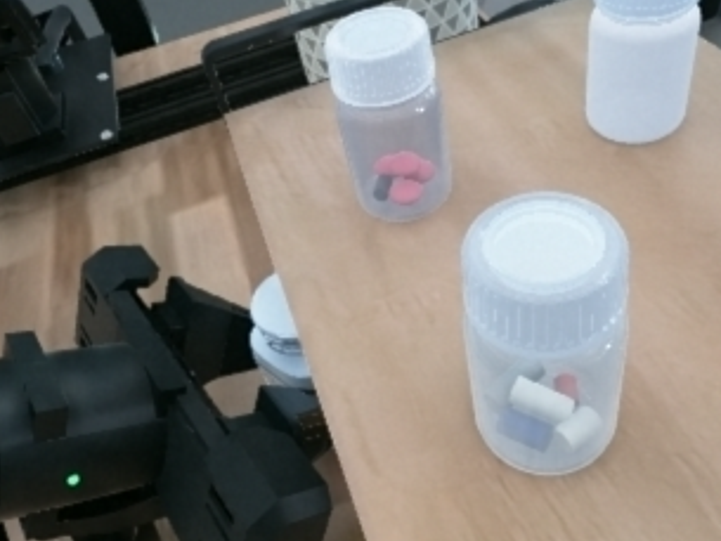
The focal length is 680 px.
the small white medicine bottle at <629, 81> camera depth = 21.9 cm.
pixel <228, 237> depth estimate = 47.9 cm.
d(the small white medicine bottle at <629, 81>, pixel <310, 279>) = 12.2 cm.
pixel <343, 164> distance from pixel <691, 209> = 12.3 cm.
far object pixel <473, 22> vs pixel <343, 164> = Pixel <473, 22>.
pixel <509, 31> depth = 30.8 cm.
